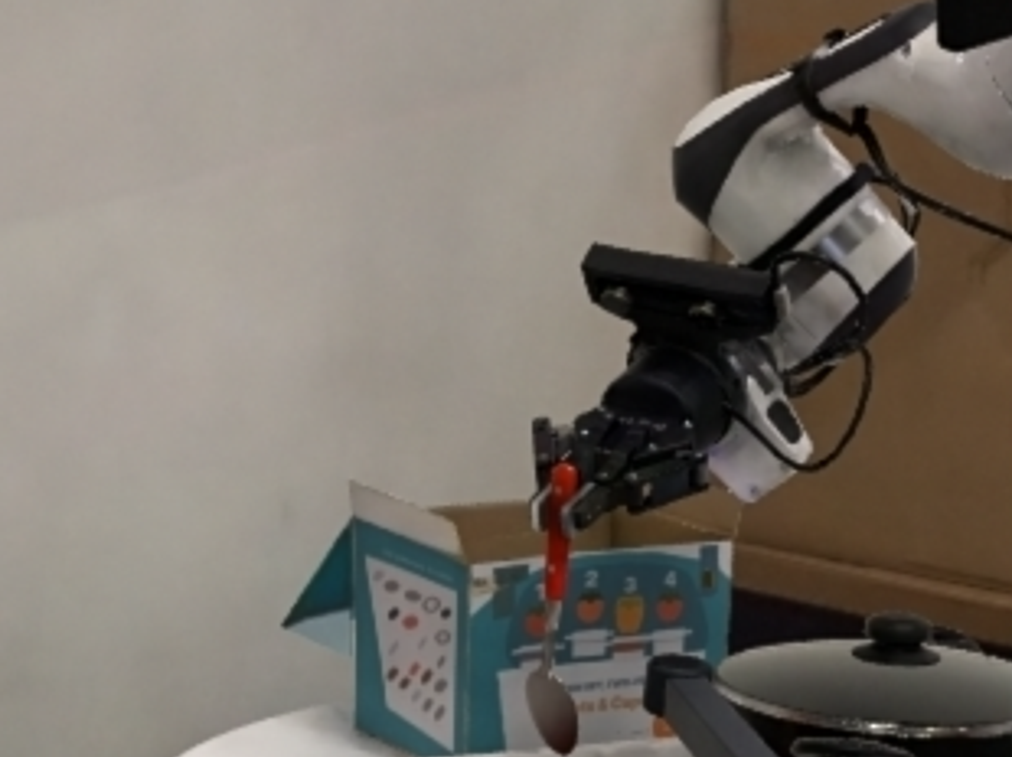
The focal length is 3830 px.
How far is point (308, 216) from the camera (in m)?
3.095
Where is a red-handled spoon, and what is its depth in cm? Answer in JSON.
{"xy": [550, 696], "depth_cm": 240.7}
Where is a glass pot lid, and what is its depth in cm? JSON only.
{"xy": [801, 683], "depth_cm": 253.2}
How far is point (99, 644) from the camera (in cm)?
297.4
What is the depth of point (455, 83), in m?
3.224
